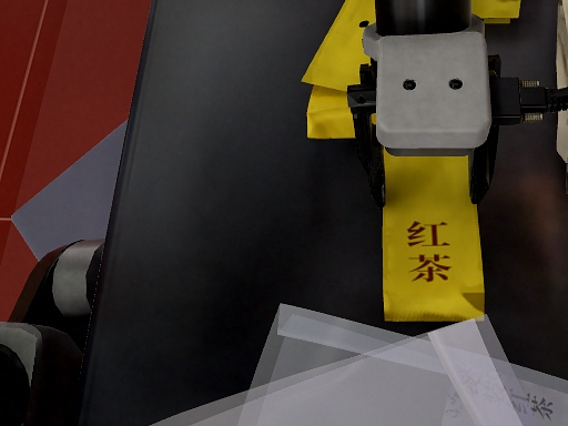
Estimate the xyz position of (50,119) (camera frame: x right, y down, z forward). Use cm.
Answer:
(-56.7, -22.8, 152.6)

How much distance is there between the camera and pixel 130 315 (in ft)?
1.534

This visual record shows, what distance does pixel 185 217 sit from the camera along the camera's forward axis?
0.486 metres

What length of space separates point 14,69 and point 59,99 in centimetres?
17.7

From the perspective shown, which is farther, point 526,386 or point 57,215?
point 57,215

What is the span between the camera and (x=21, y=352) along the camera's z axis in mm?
504

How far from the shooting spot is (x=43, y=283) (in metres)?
0.570

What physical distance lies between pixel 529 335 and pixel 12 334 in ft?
1.294

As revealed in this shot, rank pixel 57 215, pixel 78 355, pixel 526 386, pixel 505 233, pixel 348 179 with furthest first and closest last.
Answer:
1. pixel 57 215
2. pixel 78 355
3. pixel 348 179
4. pixel 505 233
5. pixel 526 386

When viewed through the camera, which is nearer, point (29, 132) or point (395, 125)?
point (395, 125)

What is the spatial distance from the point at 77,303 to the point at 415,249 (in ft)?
1.081

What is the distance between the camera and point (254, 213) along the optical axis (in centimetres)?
47.5

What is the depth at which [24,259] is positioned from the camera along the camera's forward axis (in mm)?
1404

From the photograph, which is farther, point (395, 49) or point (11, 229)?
point (11, 229)

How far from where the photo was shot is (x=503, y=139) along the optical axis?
454 mm

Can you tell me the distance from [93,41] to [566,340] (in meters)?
1.448

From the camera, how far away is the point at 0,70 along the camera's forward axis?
1.617m

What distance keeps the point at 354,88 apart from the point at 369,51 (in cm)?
2.2

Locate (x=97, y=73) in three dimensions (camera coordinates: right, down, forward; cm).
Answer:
(-45.9, -34.2, 154.4)

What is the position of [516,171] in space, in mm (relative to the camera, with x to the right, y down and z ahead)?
(164, -29, 444)

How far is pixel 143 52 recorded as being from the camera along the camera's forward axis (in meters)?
0.551

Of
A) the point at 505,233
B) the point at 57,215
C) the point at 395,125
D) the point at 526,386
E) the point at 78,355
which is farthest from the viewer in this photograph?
the point at 57,215

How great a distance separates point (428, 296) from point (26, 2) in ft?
5.410
